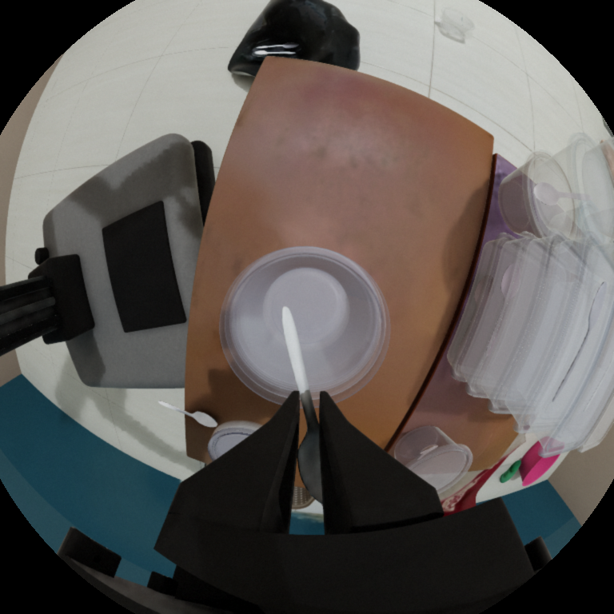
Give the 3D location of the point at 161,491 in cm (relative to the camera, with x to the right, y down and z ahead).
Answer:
(-58.3, 73.7, 64.5)

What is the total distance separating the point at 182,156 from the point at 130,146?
1.217 ft

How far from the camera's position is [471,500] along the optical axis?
772 mm

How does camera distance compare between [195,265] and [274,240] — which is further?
[195,265]

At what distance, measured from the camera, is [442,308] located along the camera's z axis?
0.25 meters

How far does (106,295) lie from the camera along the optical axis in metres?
0.35

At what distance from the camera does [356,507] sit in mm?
33

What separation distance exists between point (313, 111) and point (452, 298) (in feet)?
0.86

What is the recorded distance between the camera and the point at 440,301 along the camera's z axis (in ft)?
0.82

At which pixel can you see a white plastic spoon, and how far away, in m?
[309, 442], 0.102 m

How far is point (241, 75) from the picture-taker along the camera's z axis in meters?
0.40

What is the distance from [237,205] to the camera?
23.0 cm

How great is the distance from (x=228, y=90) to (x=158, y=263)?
1.571 ft

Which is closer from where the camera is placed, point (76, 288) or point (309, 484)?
point (309, 484)

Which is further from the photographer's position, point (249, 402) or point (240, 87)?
point (240, 87)

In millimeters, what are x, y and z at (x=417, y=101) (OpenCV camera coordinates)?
(130, -241, 192)

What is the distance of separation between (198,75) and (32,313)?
679 millimetres

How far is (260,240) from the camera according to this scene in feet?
0.79
